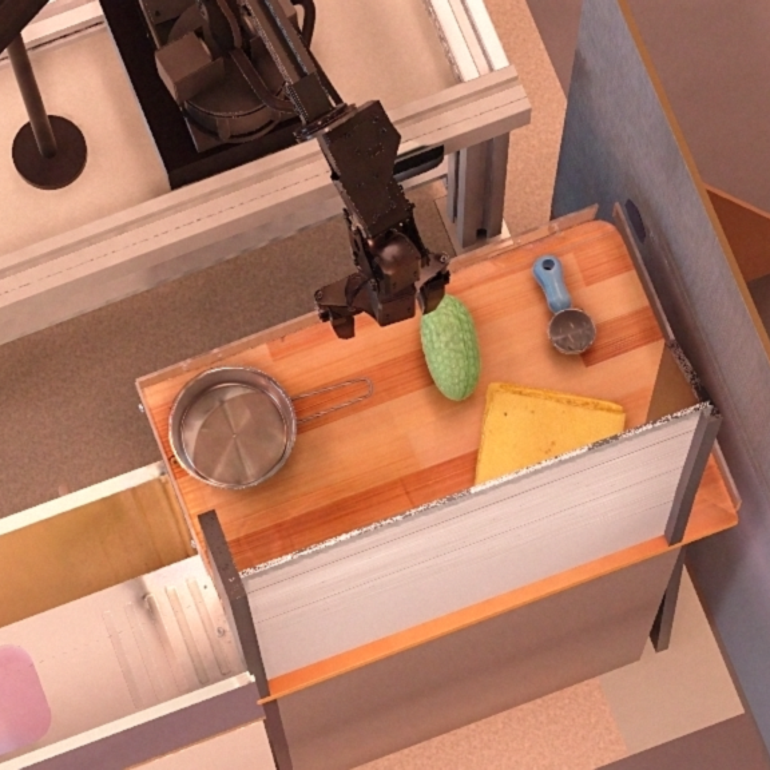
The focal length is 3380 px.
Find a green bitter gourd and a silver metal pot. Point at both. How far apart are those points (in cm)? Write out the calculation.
Green bitter gourd: at (447, 325), depth ≈ 256.1 cm
Silver metal pot: at (230, 404), depth ≈ 259.3 cm
Offset across the image ≈ 17.5 cm
Depth offset = 259.3 - 256.1 = 3.2 cm
Distance = √(offset across the image² + depth offset²) = √(17.5² + 3.2²) = 17.8 cm
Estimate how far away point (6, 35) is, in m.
2.29
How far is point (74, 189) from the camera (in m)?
2.70
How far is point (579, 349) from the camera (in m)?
2.59
